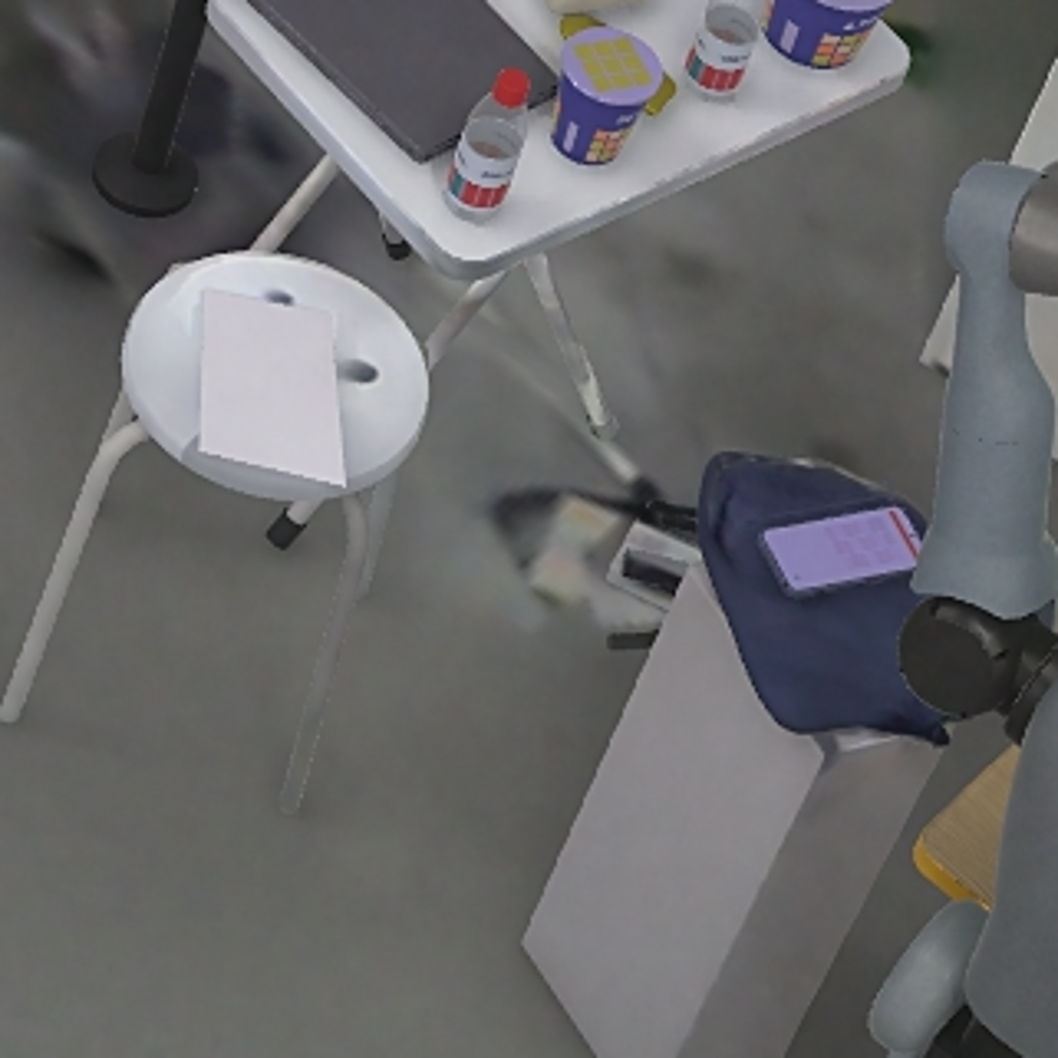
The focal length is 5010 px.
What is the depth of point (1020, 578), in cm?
388.1
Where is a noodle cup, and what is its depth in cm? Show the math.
Location: (585, 107)
Endpoints: (597, 164), (616, 30)
Apparent size = sqrt((616 - 597)^2 + (164 - 30)^2) = 135 px
Real size: about 13.1 cm
Depth = focal length * real size / apparent size = 5010 * 13.1 / 135 = 486.2 cm
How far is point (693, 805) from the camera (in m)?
4.778
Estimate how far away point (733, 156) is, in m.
4.945
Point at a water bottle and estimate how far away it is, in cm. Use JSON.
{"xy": [723, 34], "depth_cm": 490.3}
